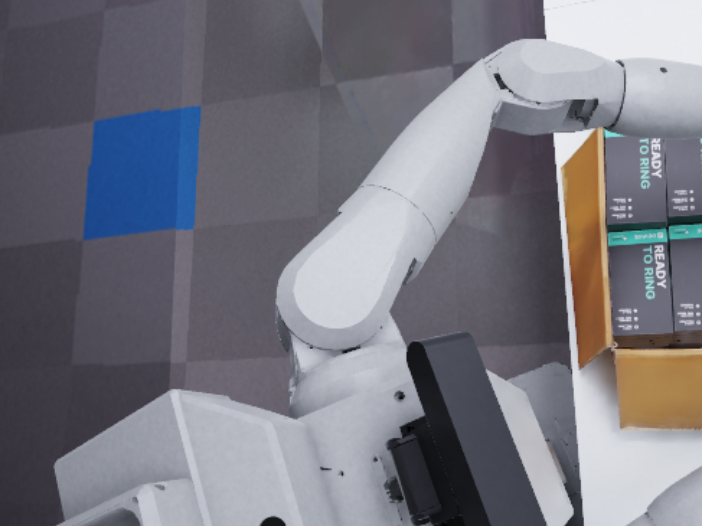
1. Depth ordering question: the point at column 639, row 9 in front of the point at column 679, row 235 relative to the camera?
No.
2. Depth ordering question: the point at column 525, row 448 in front of the box @ column 634, row 288 relative to the camera?
Yes.
3. Depth ordering question: the point at column 591, row 464 in front of the point at column 180, row 505 relative to the camera?
No.
4. Depth ordering question: the point at column 658, row 322 in front of the point at column 473, row 456 relative to the camera?
No.
